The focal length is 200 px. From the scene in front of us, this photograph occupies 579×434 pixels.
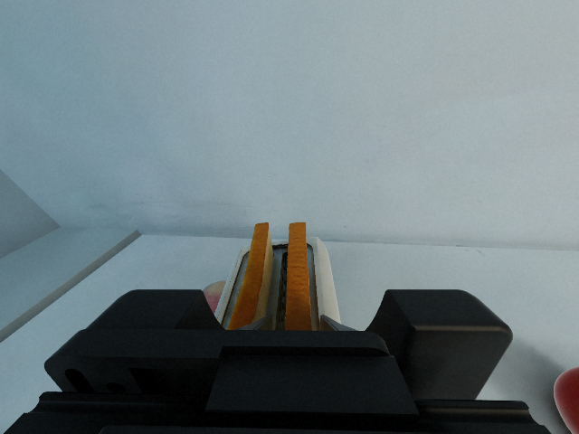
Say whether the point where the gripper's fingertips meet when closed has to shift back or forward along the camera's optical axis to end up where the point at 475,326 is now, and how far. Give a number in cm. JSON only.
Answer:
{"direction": "back", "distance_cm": 10.9}

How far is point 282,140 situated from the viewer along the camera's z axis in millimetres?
386

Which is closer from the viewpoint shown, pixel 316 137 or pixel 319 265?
pixel 319 265

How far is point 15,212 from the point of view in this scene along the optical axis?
0.798 m

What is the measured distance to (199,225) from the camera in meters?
0.618

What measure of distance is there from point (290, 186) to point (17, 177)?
1114 mm

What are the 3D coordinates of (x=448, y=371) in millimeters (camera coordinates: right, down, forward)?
(34, 33, 42)

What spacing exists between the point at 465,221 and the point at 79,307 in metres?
0.877

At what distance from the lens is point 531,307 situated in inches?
11.36

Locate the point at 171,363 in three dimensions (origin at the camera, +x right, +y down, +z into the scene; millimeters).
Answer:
(-20, 24, 33)

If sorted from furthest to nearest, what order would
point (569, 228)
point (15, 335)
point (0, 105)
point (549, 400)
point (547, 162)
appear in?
point (0, 105) > point (15, 335) > point (569, 228) > point (547, 162) > point (549, 400)

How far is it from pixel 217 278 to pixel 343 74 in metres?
0.471

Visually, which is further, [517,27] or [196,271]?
[196,271]

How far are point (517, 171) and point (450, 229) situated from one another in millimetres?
133

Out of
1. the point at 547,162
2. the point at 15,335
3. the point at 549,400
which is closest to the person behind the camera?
the point at 549,400

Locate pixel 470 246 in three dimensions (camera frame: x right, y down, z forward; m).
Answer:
(0.374, 0.061, 0.404)

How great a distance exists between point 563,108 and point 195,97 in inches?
22.22

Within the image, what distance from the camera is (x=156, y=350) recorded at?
33 mm

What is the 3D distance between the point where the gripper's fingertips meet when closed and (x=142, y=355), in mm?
129

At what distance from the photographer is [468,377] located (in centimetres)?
4.3

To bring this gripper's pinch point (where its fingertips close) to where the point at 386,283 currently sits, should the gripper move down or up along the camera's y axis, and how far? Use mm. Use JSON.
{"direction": "down", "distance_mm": 48}

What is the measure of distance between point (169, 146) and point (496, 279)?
709mm

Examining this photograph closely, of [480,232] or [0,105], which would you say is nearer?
[480,232]

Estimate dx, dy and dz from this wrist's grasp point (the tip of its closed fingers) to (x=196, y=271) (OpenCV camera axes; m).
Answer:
(-0.239, 0.062, 0.350)

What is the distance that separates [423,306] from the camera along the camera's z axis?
4.1cm

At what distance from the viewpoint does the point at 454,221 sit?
38.4 cm

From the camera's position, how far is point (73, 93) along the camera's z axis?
461 mm
